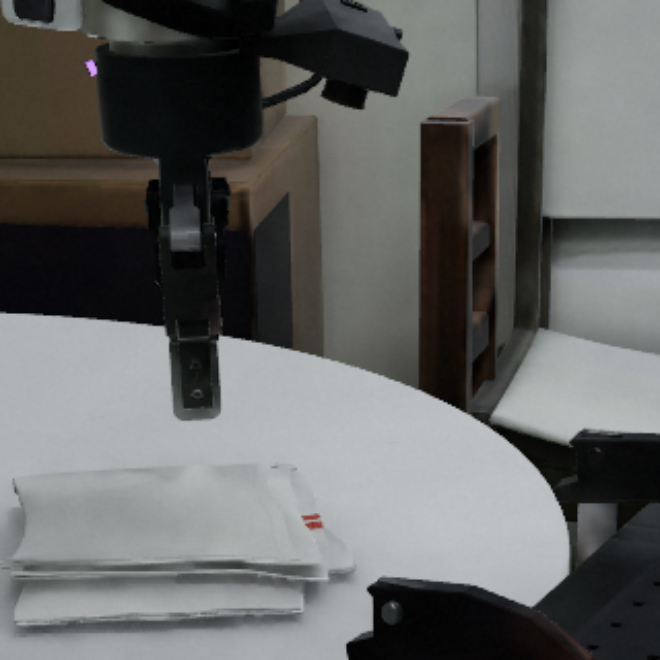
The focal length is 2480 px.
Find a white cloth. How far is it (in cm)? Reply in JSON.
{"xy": [159, 522], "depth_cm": 125.4}
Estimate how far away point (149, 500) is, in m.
1.287
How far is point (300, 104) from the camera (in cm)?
248.8
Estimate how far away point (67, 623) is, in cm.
118.4
